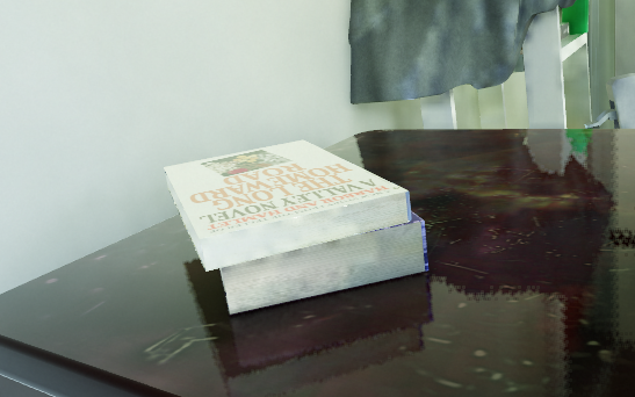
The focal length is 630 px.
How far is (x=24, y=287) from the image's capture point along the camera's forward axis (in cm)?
39.0

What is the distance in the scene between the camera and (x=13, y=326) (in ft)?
1.10

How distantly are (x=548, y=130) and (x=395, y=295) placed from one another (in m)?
0.36

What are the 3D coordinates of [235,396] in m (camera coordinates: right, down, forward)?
(-0.032, 0.077, 0.247)

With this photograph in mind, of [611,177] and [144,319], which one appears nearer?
[144,319]

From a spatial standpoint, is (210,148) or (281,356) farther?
(210,148)

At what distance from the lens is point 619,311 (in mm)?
269

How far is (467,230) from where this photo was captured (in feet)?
1.26

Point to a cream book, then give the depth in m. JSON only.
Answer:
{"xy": [257, 187], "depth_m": 0.366}

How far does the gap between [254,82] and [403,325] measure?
1.437 ft

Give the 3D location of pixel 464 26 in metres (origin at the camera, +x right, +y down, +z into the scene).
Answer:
(0.176, -0.206, 0.753)

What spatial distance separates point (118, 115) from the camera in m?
0.53

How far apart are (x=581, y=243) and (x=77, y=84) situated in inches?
15.08

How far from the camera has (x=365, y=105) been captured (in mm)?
854

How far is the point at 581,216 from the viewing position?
1.249 ft

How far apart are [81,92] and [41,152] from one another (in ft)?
0.20

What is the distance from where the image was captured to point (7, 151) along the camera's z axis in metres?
0.46

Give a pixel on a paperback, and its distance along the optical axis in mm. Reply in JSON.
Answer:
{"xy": [245, 295], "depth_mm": 313}

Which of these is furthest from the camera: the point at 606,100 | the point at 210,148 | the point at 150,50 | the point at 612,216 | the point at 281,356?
the point at 606,100
